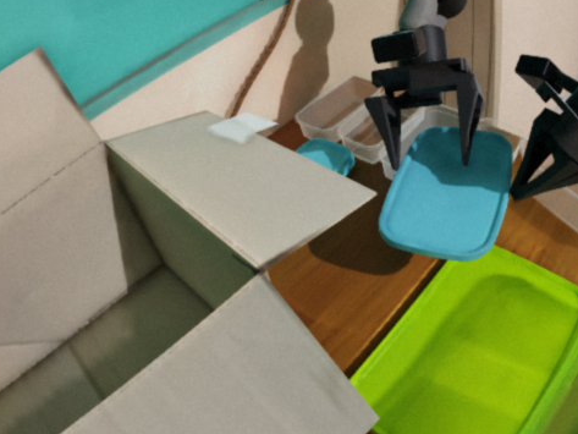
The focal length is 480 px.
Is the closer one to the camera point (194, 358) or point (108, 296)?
point (194, 358)

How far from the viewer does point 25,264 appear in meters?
0.430

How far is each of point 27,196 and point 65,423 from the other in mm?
239

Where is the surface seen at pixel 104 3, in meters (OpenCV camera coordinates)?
(-0.201, -0.238, 0.461)

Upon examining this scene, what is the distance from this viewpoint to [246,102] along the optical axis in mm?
650

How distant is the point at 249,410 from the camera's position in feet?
0.875

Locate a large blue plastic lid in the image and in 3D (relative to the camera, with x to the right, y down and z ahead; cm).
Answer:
[435, 177], at (15.3, -3.9, 47.8)

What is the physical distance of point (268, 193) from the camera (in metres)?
0.367

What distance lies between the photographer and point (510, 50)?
4.003ft

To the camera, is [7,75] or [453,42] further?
[453,42]

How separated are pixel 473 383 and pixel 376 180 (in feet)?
0.959

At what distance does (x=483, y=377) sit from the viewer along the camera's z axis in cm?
38.6

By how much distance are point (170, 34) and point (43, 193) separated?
25.4 cm

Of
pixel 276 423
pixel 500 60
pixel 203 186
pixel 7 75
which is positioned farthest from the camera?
pixel 500 60

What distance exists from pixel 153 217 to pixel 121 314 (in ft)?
0.459

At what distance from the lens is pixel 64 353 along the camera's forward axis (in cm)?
48.6

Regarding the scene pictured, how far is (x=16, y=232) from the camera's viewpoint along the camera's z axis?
412 millimetres

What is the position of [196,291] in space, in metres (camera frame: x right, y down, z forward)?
(-0.102, 0.084, 0.517)
